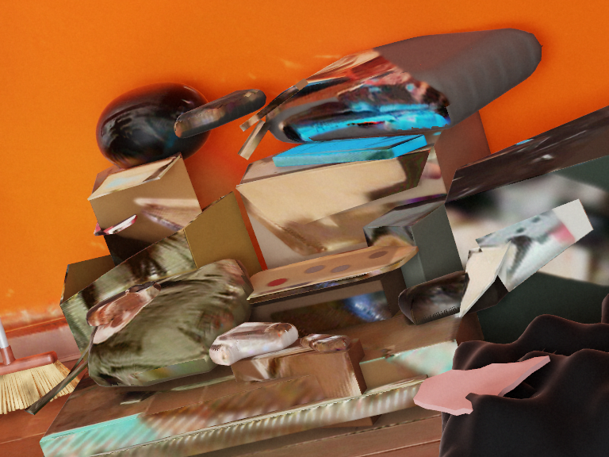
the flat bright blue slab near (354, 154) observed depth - 3.97 meters.
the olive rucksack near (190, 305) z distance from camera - 3.89 meters.
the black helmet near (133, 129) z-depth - 4.09 meters.
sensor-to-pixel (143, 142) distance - 4.09 meters.
